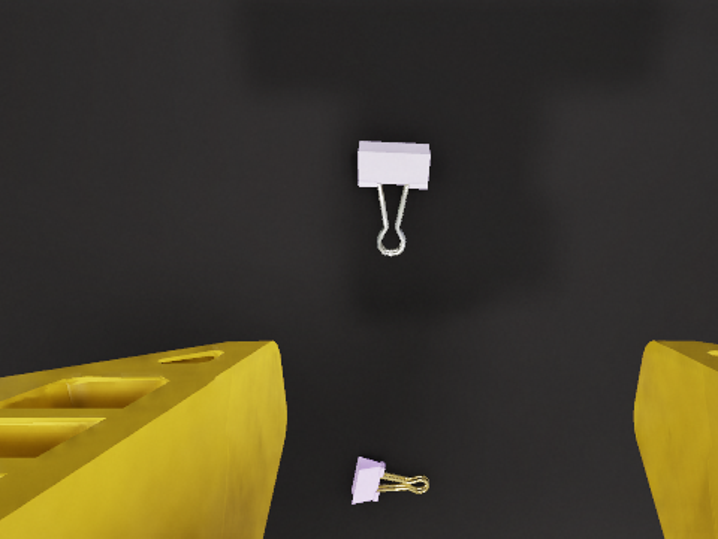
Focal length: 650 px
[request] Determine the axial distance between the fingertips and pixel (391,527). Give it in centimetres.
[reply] 10.4 cm
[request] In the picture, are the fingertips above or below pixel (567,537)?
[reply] above
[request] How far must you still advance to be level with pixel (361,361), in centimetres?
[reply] 10.6 cm
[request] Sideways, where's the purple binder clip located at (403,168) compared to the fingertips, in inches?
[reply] left: 0.5 in
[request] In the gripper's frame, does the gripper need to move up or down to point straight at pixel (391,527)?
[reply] down
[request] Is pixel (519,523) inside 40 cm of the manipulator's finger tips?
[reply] yes
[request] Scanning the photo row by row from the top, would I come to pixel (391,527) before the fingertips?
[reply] no
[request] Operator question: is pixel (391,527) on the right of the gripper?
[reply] no
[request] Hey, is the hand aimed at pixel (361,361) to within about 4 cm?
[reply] no
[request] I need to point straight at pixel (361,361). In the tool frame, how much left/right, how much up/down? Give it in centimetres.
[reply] left: 2.7 cm, down: 6.9 cm
